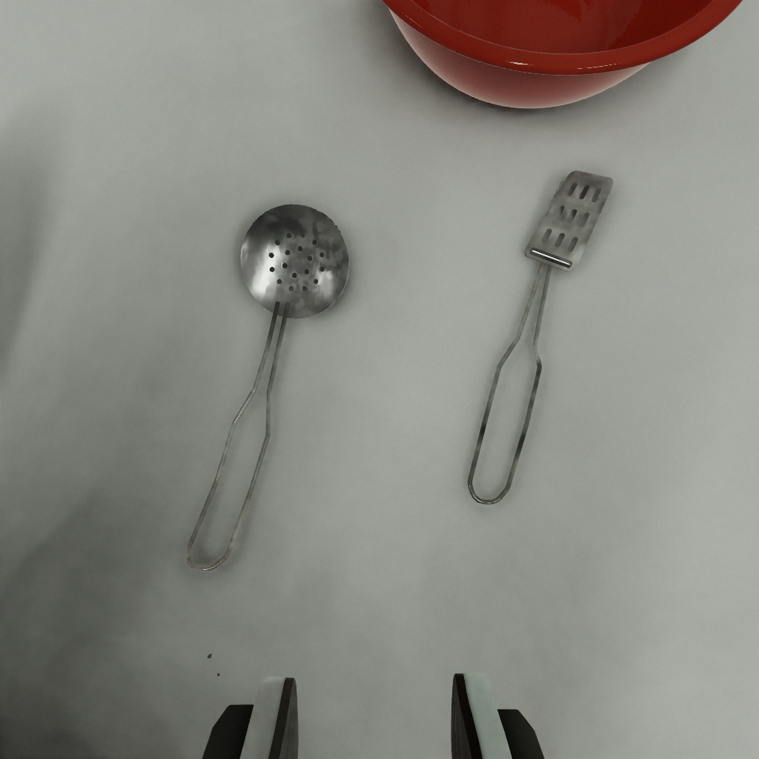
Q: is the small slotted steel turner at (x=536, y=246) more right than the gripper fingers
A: yes
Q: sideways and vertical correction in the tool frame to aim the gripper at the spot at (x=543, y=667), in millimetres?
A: To center the spot at (x=543, y=667) on the tool axis, the gripper moves 61mm right and 60mm down.
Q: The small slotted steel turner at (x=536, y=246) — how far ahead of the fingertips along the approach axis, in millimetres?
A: Along the tool axis, the small slotted steel turner at (x=536, y=246) sits beyond the tool tip by 160mm.
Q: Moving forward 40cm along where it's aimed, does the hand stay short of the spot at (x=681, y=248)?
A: no
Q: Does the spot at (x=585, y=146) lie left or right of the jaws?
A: To line up with the spot at (x=585, y=146), the gripper must shift right.
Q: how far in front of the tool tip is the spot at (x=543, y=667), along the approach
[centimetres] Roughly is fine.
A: The forward offset of the spot at (x=543, y=667) from the gripper's fingertips along the tool axis is 8cm.
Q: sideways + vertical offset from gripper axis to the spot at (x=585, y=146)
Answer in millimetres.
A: The sideways and vertical offset from the gripper's axis to the spot at (x=585, y=146) is 95mm right and 132mm up.
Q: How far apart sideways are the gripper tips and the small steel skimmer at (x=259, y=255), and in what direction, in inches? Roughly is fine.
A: The left-right offset of the small steel skimmer at (x=259, y=255) with respect to the end effector is 2in left.
